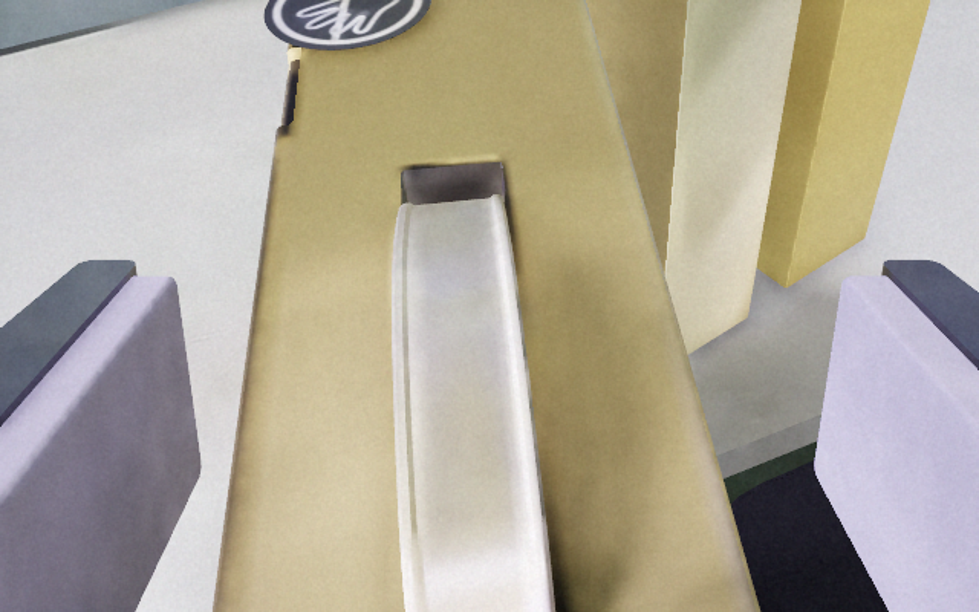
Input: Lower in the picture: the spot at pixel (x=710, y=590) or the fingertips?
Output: The spot at pixel (x=710, y=590).
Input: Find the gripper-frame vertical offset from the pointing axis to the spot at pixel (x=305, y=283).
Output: Down: 2.9cm.
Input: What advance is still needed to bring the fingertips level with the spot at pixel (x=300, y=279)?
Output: 9.1cm.
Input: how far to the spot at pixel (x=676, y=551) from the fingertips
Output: 6.5cm.
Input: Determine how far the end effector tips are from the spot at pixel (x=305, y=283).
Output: 10.1cm.
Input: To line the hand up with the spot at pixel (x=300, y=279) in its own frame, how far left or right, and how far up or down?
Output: Left: 3.4cm, down: 2.9cm.
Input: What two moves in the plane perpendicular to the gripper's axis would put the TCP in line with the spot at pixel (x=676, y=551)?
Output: Right: 2.3cm, down: 4.7cm.
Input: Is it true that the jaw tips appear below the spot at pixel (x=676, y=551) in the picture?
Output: No.
